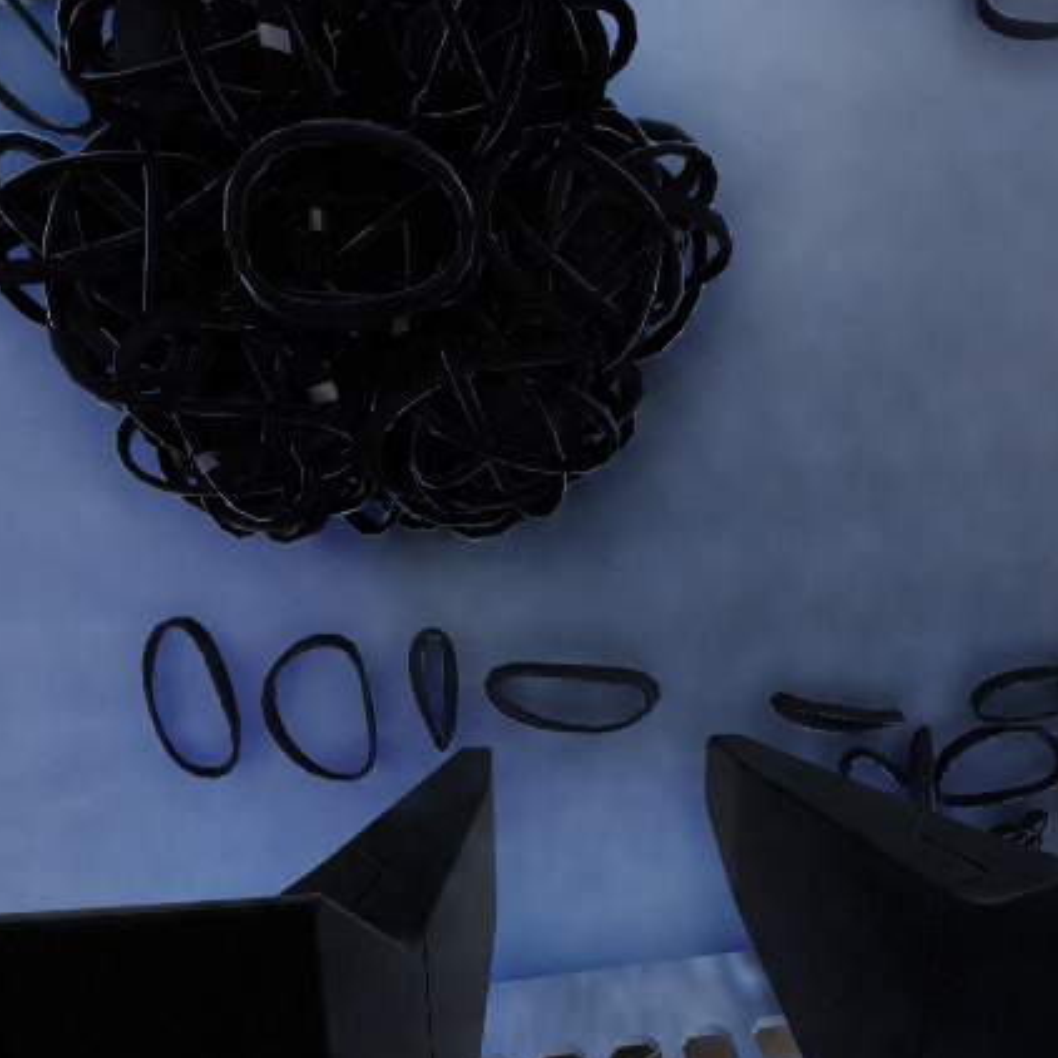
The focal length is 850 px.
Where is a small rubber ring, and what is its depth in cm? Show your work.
Position in the image: (653, 690)
Opposite edges: (486, 694), (656, 703)
Apparent span = √((656 - 486)² + (703 - 694)²) = 170 px
True span ≈ 2.5 cm
Depth = focal length × true span / apparent span = 850 × 2.5 / 170 = 12.5 cm
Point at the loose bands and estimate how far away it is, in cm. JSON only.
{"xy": [918, 793], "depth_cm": 13.0}
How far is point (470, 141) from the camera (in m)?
0.085
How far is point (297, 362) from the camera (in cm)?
8.6
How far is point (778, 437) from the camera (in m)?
0.119
